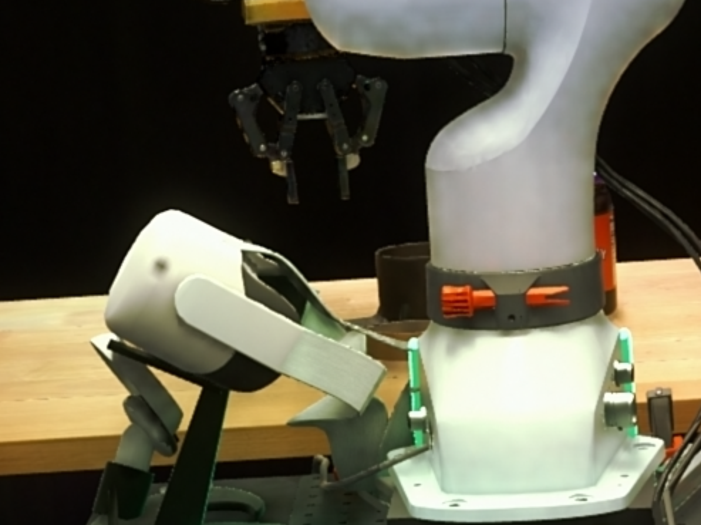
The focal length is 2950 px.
**Estimate, in the real 3D scene, the distance from the white vr headset at column 243, row 337 to pixel column 698, row 491. Round it. Say it as you would aloud.**
One foot

**From the camera, how far is the white vr headset at column 243, row 337? Round it. Say it as you would aloud.**
Six feet

**From the camera's point of view, is pixel column 113, row 87 or pixel column 64, row 448 farther away?**
Pixel column 113, row 87

**Depth order question: does pixel column 310, row 238 come after pixel column 391, row 312 going away from the camera? Return a boolean.**
True

